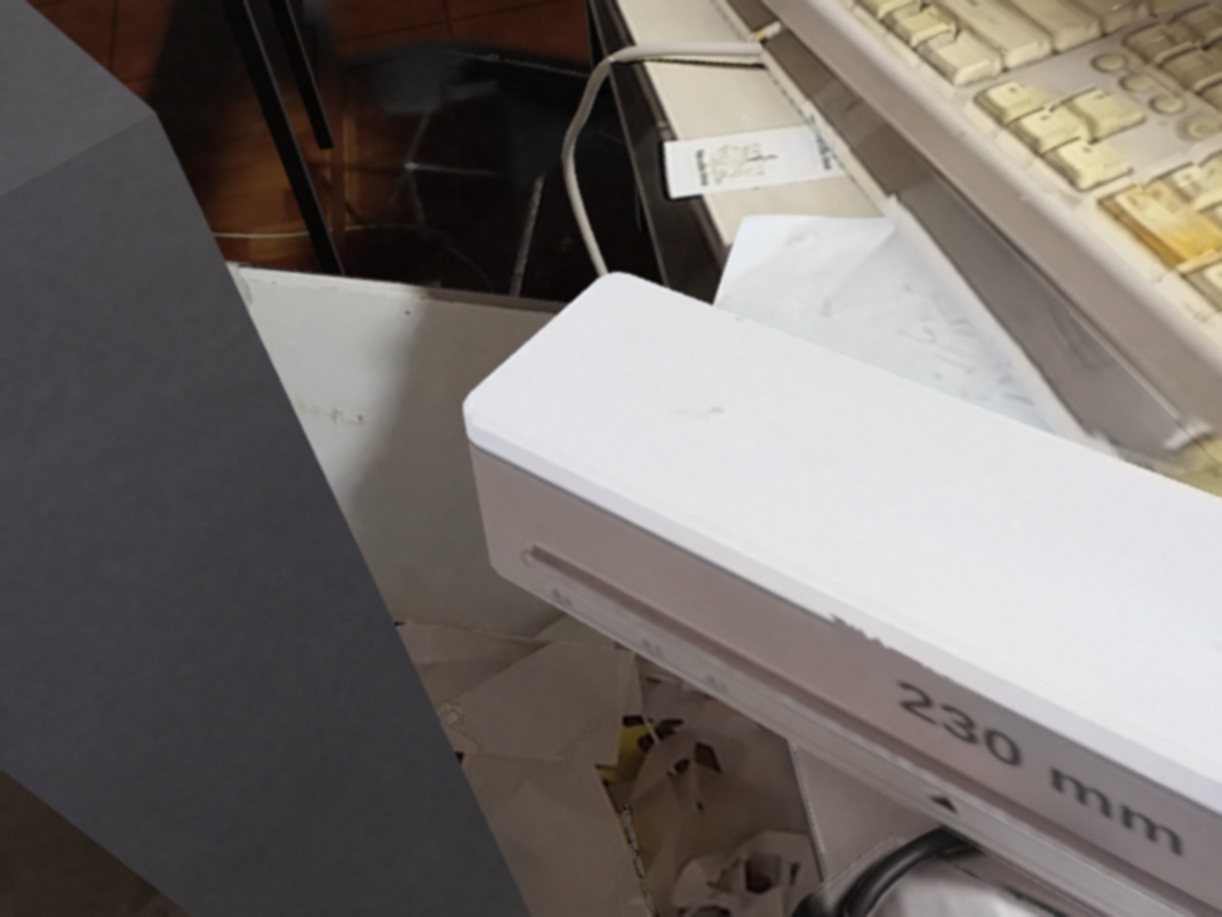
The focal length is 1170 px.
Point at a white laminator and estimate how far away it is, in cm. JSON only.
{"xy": [745, 465], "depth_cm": 27.0}
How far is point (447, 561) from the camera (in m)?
1.014
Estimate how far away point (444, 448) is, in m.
0.964
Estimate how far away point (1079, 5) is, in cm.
41.6
